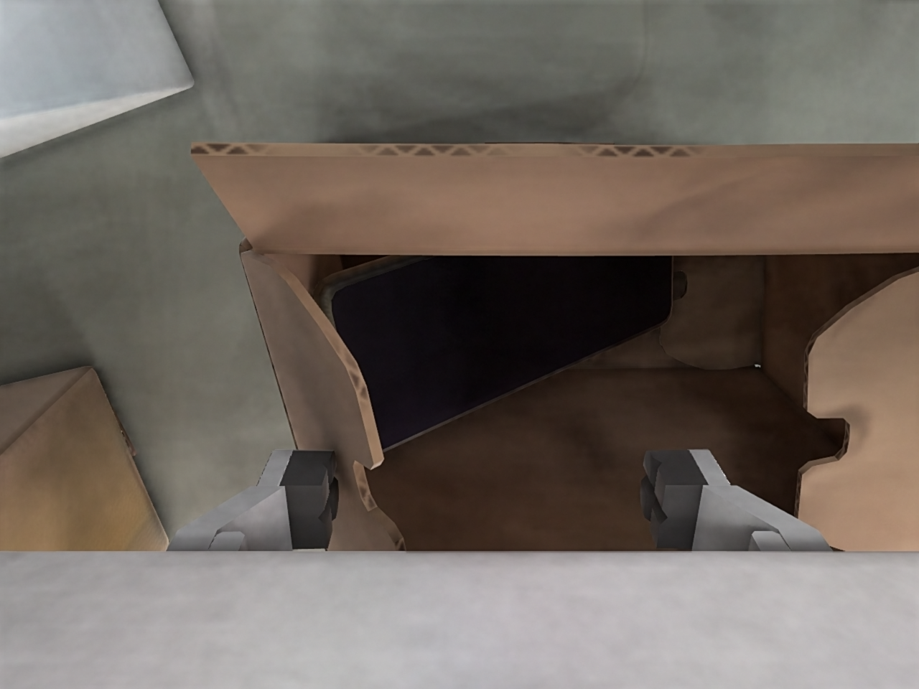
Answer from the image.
### Determine whether the spot at (604, 524) is positioned to the right of the gripper in the frame. Answer yes or no.
Yes.

### How much does the wrist need to advance for the fingertips to be even with the spot at (118, 425)?
15.8 centimeters.

### the move, not forward, that aims the claw at the spot at (12, 533)?
Left 17.6 centimeters and down 7.2 centimeters.

### What lateral offset do the fingertips have to make up to be aligned with the spot at (118, 425)?
Left 18.0 centimeters.

### Is the spot at (604, 524) higher or lower than the gripper's aim point in the wrist camera, and by what distance?
Down 5.5 centimeters.

### How far in front of the end effector tip, along its axis, is the spot at (12, 533)?
6.4 centimeters.

